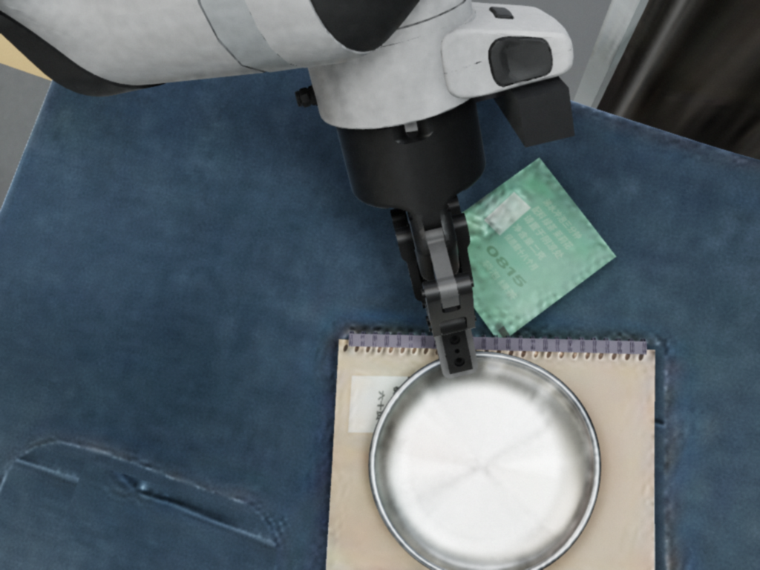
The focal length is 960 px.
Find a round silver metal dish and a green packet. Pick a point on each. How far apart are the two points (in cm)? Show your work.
Round silver metal dish: pixel (501, 476), depth ≈ 58.7 cm
Green packet: pixel (551, 240), depth ≈ 62.3 cm
Gap across the image ≈ 15.0 cm
Depth gap = 62.3 - 58.7 = 3.6 cm
Straight-line distance = sqrt(gap across the image^2 + depth gap^2) = sqrt(15.0^2 + 3.6^2) = 15.4 cm
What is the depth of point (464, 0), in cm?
46.4
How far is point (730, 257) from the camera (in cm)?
62.0
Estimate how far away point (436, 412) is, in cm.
59.1
